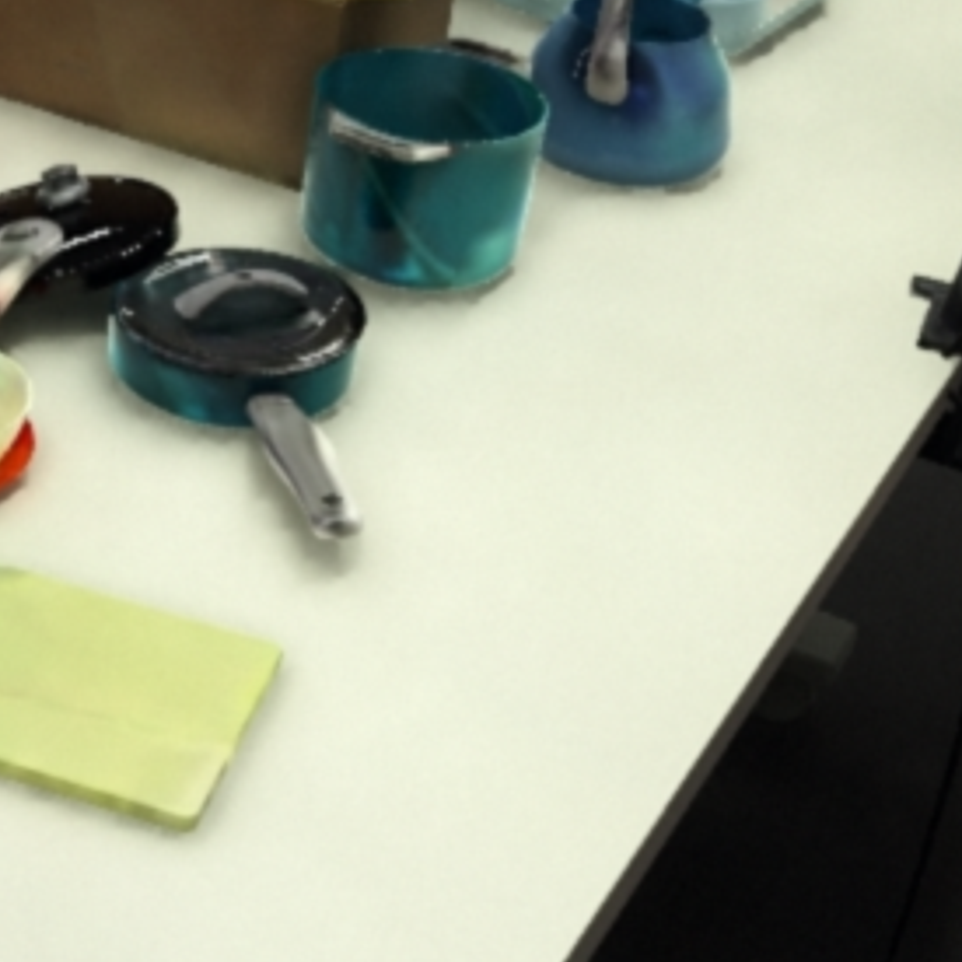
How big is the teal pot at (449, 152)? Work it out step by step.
Physical span: about 11.0 cm
Edge pixels: (307, 148), (534, 176)
Span in the image = sqrt((534 - 307)^2 + (176 - 148)^2) = 229 px
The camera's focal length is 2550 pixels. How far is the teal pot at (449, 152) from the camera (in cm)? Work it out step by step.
Distance from the camera = focal length * physical span / span in the image = 2550 * 11.0 / 229 = 122.5 cm
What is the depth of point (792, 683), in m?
2.173
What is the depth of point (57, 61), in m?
1.349
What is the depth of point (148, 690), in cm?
94.3
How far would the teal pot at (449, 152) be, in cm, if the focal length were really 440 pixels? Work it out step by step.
Distance from the camera = focal length * physical span / span in the image = 440 * 11.0 / 229 = 21.1 cm
